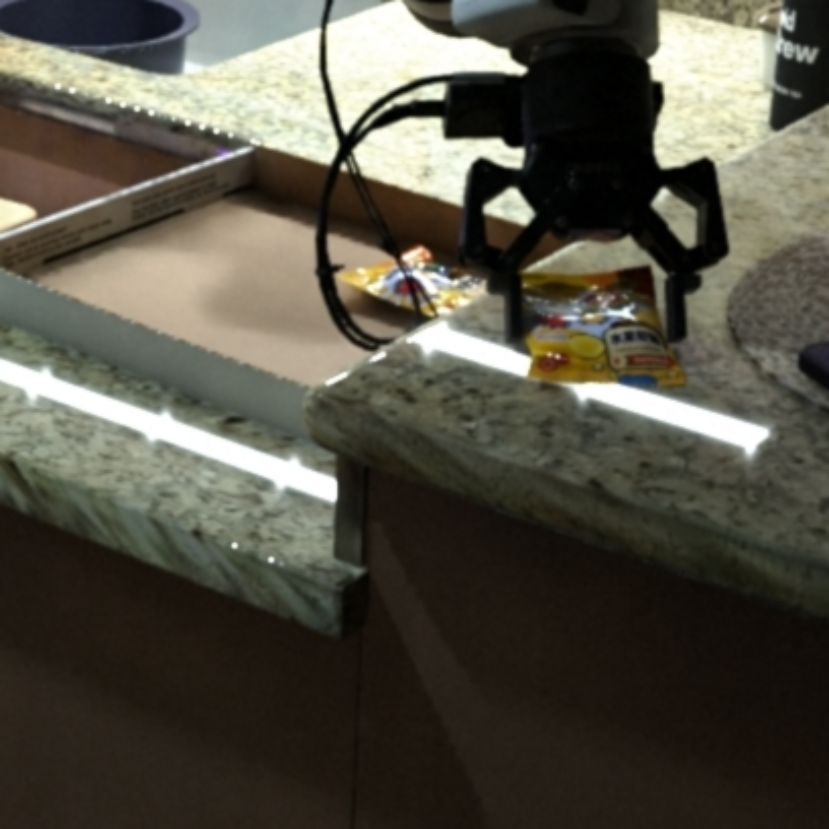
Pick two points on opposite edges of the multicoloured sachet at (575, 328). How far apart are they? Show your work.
Actual size ≈ 8.3 cm
Opposite edges: (522, 331), (662, 324)
Apparent size = sqrt((662 - 522)^2 + (331 - 324)^2) = 140 px
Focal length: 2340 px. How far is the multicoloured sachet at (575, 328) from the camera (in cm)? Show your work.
Distance from the camera = focal length * actual size / apparent size = 2340 * 8.3 / 140 = 138.7 cm
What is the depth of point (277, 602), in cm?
135.1
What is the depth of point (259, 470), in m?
1.44
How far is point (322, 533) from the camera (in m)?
1.37
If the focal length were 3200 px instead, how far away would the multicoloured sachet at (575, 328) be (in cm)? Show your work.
Distance from the camera = focal length * actual size / apparent size = 3200 * 8.3 / 140 = 189.7 cm
